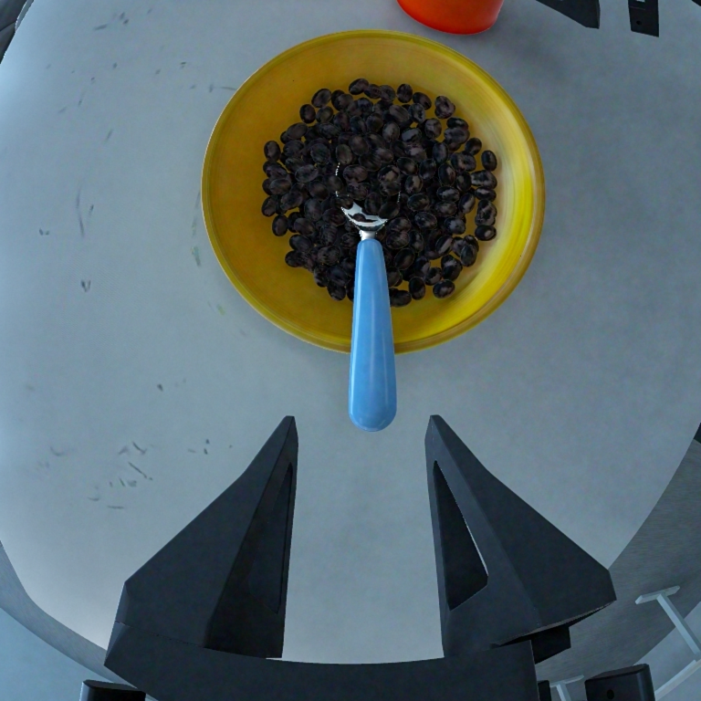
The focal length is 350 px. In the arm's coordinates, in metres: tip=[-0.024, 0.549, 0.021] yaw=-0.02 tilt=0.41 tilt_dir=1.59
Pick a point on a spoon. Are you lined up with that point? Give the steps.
Spoon: at (373, 379)
Where the gripper would land: (361, 403)
Offset right in the image ≈ 0.005 m
Offset up in the image ≈ 0.009 m
Image right, in the arm's axes = (cos(yaw), sin(yaw)) = (cos(-0.02), sin(-0.02)) = (1.000, -0.020)
Image up, in the arm's axes = (-sin(yaw), cos(yaw)) = (0.020, 1.000)
Move = offset right * image right + offset up * image up = 0.005 * (1.000, -0.020) + 0.009 * (0.020, 1.000) = (0.005, 0.009) m
New position = tip + move = (-0.024, 0.549) + (0.005, 0.009) = (-0.019, 0.558) m
Length of the move = sqrt(0.005^2 + 0.009^2) = 0.010 m
Lined up (within 0.02 m)? 0.010 < 0.02, so yes
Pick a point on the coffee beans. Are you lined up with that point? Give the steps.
Coffee beans: at (438, 242)
Where the gripper would land: (361, 403)
Offset right in the image ≈ 0.037 m
Offset up in the image ≈ 0.065 m
Image right, in the arm's axes = (cos(yaw), sin(yaw)) = (cos(-0.02), sin(-0.02)) = (1.000, -0.020)
Image up, in the arm's axes = (-sin(yaw), cos(yaw)) = (0.020, 1.000)
Move = offset right * image right + offset up * image up = 0.037 * (1.000, -0.020) + 0.065 * (0.020, 1.000) = (0.038, 0.064) m
New position = tip + move = (-0.024, 0.549) + (0.038, 0.064) = (0.014, 0.613) m
Length of the move = sqrt(0.038^2 + 0.064^2) = 0.074 m
Lined up (within 0.02 m)? 0.074 >= 0.02, so no
